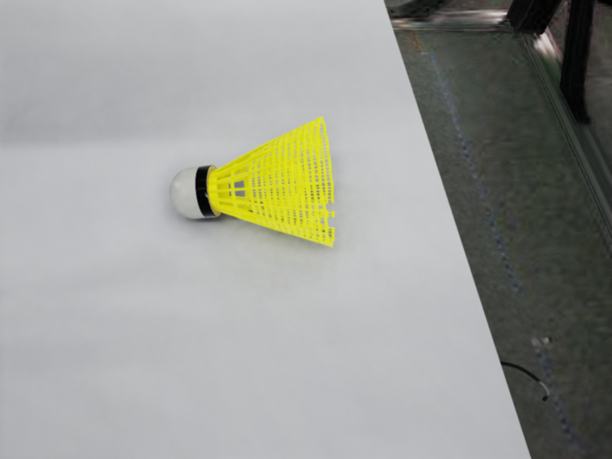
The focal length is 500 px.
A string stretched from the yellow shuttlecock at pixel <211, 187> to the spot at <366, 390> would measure 0.114 m.
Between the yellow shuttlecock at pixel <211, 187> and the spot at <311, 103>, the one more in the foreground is the yellow shuttlecock at pixel <211, 187>.
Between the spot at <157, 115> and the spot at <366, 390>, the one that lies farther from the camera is the spot at <157, 115>.
